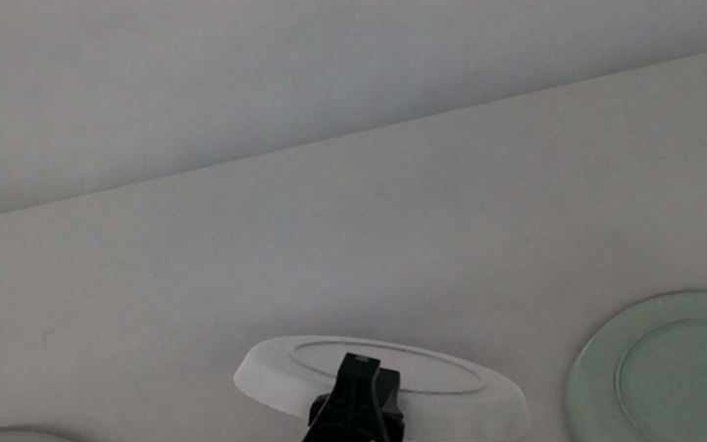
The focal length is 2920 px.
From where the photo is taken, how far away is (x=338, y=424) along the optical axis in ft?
5.41

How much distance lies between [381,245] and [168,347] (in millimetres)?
171

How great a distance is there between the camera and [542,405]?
1915 millimetres

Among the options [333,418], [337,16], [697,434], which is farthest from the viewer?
[337,16]

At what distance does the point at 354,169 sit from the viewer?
206.1 centimetres

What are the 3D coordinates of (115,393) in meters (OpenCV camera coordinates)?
(-0.156, 0.113, 1.918)

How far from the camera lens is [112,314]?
1966mm

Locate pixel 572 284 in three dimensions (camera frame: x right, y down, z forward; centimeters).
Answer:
(14.9, 4.3, 198.8)

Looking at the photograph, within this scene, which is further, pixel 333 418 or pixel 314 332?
pixel 314 332

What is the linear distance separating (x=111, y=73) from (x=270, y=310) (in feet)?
0.63

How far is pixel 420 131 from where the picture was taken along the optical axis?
208.7cm

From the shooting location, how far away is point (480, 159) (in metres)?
2.07

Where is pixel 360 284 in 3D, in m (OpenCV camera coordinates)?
(0.005, 0.043, 1.986)

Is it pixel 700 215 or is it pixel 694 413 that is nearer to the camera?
pixel 694 413

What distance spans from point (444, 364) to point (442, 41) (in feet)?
1.00

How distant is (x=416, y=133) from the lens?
2085 mm

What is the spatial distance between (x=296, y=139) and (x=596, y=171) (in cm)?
21.4

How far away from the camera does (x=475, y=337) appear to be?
195.5 cm

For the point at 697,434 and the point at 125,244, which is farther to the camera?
the point at 125,244

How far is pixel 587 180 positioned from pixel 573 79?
0.329ft

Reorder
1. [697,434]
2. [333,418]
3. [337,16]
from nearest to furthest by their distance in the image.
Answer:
[333,418] → [697,434] → [337,16]

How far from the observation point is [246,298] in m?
1.98

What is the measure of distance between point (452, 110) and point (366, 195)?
106 millimetres
